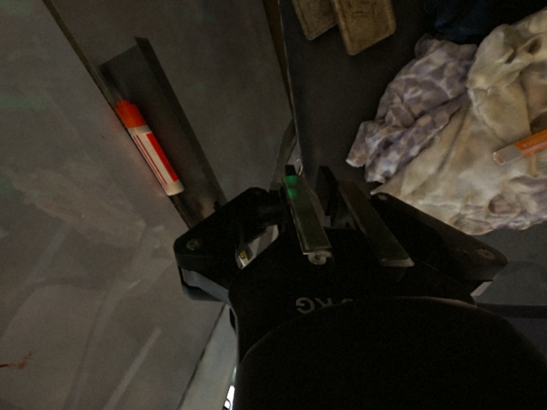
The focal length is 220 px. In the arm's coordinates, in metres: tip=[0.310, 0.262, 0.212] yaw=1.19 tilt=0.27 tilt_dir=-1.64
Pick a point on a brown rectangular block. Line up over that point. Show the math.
Brown rectangular block: pixel (315, 14)
Going straight down, the gripper lands at: (321, 113)
Error right in the picture ≈ -0.028 m
Error up in the picture ≈ 0.117 m
Picture right, in the arm's axes = (cos(yaw), sin(yaw)) = (cos(1.19), sin(1.19)) = (0.372, 0.928)
Picture up, in the arm's axes = (-sin(yaw), cos(yaw)) = (-0.928, 0.372)
Move = error right * picture right + error up * picture up = -0.028 * (0.372, 0.928) + 0.117 * (-0.928, 0.372) = (-0.119, 0.018) m
New position = tip + move = (0.310, 0.262) + (-0.119, 0.018) = (0.191, 0.280) m
Distance to move = sqrt((-0.119)^2 + 0.018^2) = 0.120 m
Lined up already (within 0.02 m)? 0.120 >= 0.02, so no
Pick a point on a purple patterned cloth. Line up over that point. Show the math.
Purple patterned cloth: pixel (414, 121)
Going straight down, the gripper lands at: (321, 113)
Error right in the picture ≈ 0.128 m
Error up in the picture ≈ 0.008 m (measured in the arm's xy plane; from this camera angle, the point appears below the landing spot)
Picture right, in the arm's axes = (cos(yaw), sin(yaw)) = (cos(1.19), sin(1.19)) = (0.372, 0.928)
Picture up, in the arm's axes = (-sin(yaw), cos(yaw)) = (-0.928, 0.372)
Move = error right * picture right + error up * picture up = 0.128 * (0.372, 0.928) + 0.008 * (-0.928, 0.372) = (0.040, 0.122) m
New position = tip + move = (0.310, 0.262) + (0.040, 0.122) = (0.350, 0.384) m
Distance to move = sqrt(0.040^2 + 0.122^2) = 0.128 m
Lined up already (within 0.02 m)? 0.128 >= 0.02, so no
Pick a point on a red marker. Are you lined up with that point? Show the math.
Red marker: pixel (152, 151)
Going straight down, the gripper lands at: (321, 113)
Error right in the picture ≈ -0.197 m
Error up in the picture ≈ -0.035 m
Picture right, in the arm's axes = (cos(yaw), sin(yaw)) = (cos(1.19), sin(1.19)) = (0.372, 0.928)
Picture up, in the arm's axes = (-sin(yaw), cos(yaw)) = (-0.928, 0.372)
Move = error right * picture right + error up * picture up = -0.197 * (0.372, 0.928) + (-0.035) * (-0.928, 0.372) = (-0.041, -0.196) m
New position = tip + move = (0.310, 0.262) + (-0.041, -0.196) = (0.269, 0.066) m
Distance to move = sqrt((-0.041)^2 + (-0.196)^2) = 0.200 m
Lined up (within 0.02 m)? 0.200 >= 0.02, so no
